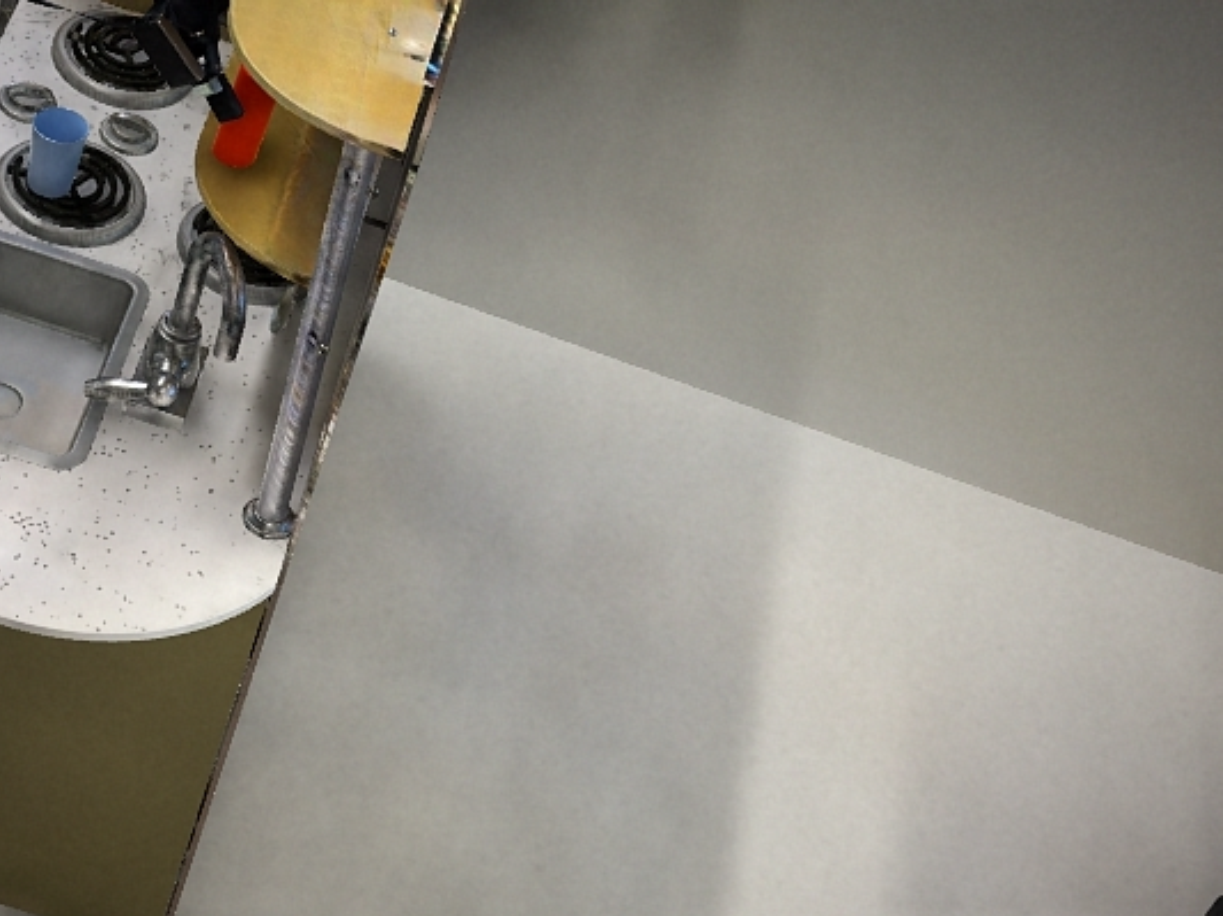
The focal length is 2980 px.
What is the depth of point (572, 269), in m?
3.603
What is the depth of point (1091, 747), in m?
3.270
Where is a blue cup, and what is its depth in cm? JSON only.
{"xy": [63, 138], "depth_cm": 256.8}
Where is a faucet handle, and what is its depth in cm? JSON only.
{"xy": [104, 386], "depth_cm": 240.0}
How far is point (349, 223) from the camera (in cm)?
216.4
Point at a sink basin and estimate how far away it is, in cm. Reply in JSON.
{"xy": [60, 317], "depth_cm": 257.3}
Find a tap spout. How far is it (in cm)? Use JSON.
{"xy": [209, 251], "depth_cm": 231.7}
